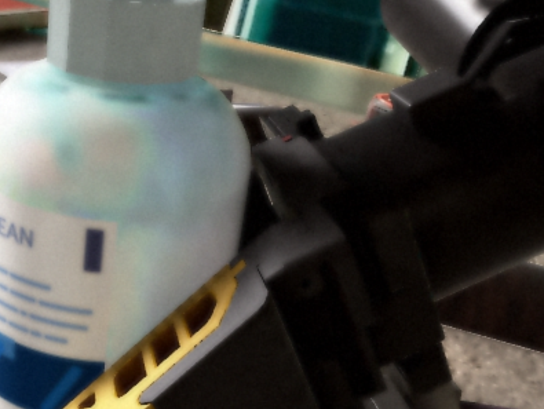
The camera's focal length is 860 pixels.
Please report the distance between the lens and point [98, 243].
19.8 cm.
Looking at this photo, is point [305, 145] or point [190, 394] farther from where the picture was taken?
Point [305, 145].
Measure the straight-line distance from point [190, 394] to point [305, 145].
8.4 cm.
What's the range from the camera to point [347, 203]?
21.2 cm.
